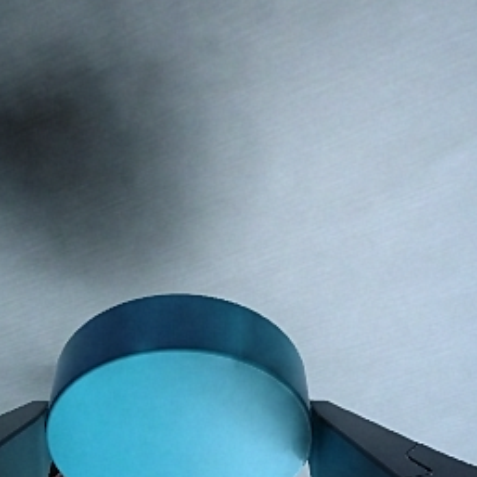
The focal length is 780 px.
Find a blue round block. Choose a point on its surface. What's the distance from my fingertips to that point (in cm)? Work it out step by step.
Where the fingertips would meet: at (189, 416), depth ≈ 15.9 cm
Blue round block: at (147, 433), depth ≈ 14.8 cm
Ahead = object depth - fingertip depth = 14.8 - 15.9 = -1.1 cm
Right of the fingertips ≈ -0.8 cm
Down from the fingertips ≈ 0.0 cm
Straight-line distance = √(ahead² + right² + down²) = √((-1.1)² + (-0.8)² + 0.0²) = 1.4 cm
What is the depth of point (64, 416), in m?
0.146
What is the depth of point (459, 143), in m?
0.168
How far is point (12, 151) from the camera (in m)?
0.170
